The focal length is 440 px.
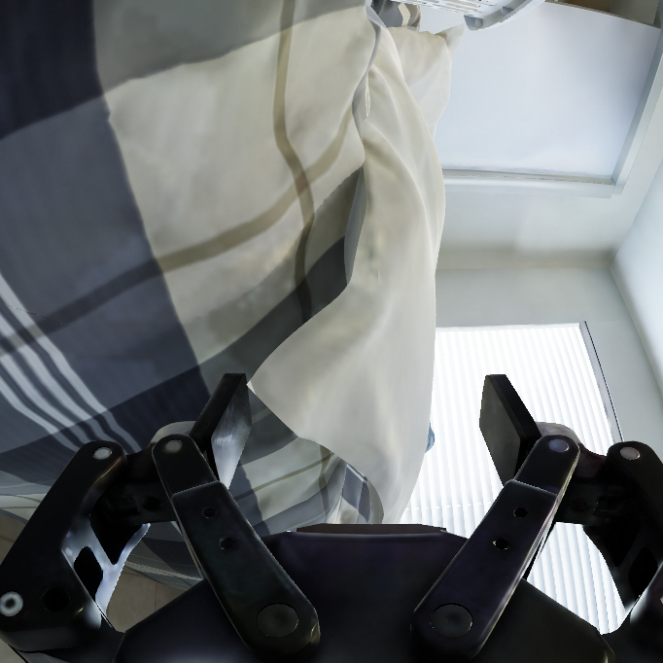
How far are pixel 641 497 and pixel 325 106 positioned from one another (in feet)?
0.69

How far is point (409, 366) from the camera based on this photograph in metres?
0.30

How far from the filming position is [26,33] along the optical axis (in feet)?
0.27

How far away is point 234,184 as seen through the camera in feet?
0.57

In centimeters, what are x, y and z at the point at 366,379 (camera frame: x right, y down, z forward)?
(1.7, 2.4, 21.9)

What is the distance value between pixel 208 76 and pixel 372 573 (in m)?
0.16

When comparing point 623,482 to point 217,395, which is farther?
point 217,395

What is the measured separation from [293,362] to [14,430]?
16.5 cm

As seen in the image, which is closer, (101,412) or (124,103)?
(124,103)

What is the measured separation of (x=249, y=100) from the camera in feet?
0.52

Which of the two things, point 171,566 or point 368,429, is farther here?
point 171,566

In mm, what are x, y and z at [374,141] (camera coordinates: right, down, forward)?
(27, -123, 268)

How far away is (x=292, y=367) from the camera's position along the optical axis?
0.15m

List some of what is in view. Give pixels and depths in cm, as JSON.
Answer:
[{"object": "cream pillow", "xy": [359, 340], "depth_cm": 18.7}]

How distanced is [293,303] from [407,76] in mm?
767

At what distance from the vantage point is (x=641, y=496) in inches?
2.99

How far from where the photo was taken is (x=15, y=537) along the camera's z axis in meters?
0.68

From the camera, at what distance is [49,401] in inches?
7.46
